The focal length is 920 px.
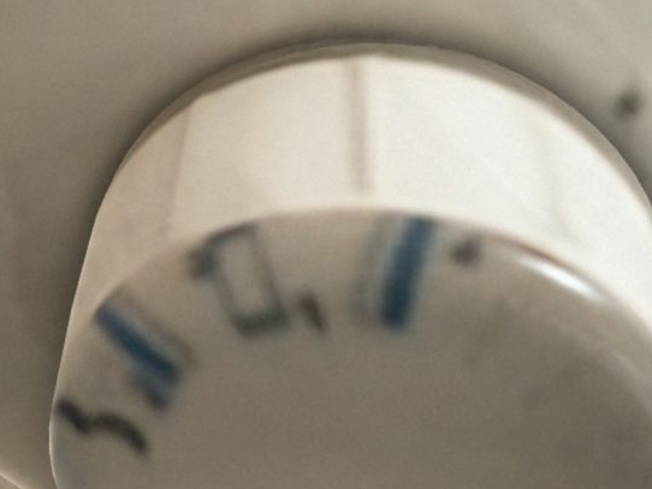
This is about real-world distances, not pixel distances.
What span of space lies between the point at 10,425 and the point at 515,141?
66mm

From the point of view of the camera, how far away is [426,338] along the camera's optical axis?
0.06m

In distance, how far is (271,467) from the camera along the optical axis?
67 mm

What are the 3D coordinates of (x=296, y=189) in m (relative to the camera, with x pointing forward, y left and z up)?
(0.062, 0.002, 0.004)

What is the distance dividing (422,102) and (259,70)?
0.047 feet

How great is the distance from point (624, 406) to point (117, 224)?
39 mm

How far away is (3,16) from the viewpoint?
77mm

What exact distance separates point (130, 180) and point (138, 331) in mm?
18

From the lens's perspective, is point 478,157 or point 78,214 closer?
point 478,157

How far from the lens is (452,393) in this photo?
0.206 ft

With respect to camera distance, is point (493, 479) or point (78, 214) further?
point (78, 214)

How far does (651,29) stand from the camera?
78mm

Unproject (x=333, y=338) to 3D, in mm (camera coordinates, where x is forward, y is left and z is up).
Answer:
(60, -1, -6)

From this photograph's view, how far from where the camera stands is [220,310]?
0.194 feet

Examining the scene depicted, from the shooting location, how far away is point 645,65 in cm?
7.9

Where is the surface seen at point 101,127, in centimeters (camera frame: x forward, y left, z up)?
(8.2, 2.0, 1.0)

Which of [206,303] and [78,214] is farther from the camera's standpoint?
[78,214]

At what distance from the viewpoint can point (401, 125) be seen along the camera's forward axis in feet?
0.22

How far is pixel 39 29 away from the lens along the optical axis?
77mm
